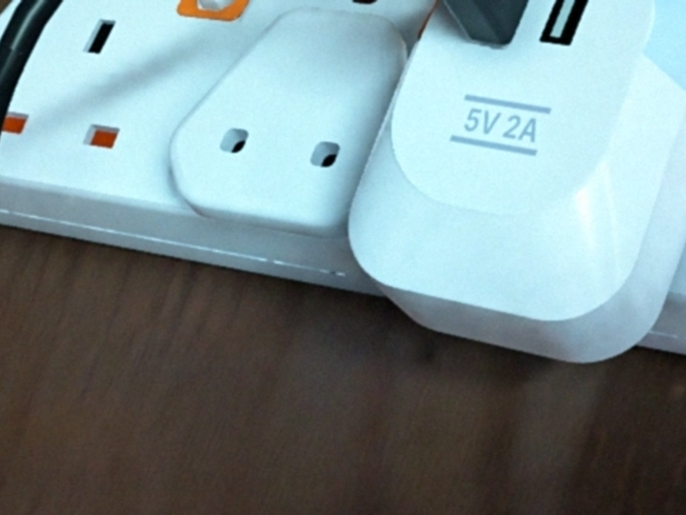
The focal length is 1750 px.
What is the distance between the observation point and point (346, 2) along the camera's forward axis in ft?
1.104

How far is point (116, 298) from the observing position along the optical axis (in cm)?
35.3

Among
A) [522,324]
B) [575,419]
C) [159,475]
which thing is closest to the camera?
[522,324]

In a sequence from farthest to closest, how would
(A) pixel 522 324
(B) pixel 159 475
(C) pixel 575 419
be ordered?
(B) pixel 159 475
(C) pixel 575 419
(A) pixel 522 324

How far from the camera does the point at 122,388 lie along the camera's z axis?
1.122ft

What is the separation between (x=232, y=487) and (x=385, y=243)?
0.070 metres

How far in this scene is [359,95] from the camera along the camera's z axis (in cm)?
31.5

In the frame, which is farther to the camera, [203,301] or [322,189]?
[203,301]

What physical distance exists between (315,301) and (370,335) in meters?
0.015

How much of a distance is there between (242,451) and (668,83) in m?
0.110

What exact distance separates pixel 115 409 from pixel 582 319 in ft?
0.370

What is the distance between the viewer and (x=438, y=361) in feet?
1.054

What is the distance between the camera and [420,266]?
27.3 centimetres

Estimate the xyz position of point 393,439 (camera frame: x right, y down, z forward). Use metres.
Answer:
(0.009, 0.033, 0.316)

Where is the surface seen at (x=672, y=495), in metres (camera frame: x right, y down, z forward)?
(0.055, 0.040, 0.294)

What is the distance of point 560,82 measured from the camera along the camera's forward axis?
268 mm

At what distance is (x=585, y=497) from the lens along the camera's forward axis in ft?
0.980

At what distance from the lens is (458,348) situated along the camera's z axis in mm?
321

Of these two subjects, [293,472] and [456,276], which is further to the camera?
[293,472]

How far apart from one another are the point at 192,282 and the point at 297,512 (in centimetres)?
5.7

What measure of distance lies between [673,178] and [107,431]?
0.127 meters

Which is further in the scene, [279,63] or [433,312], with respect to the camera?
[279,63]

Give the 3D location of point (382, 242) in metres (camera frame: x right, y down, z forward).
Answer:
(0.006, -0.002, 0.276)
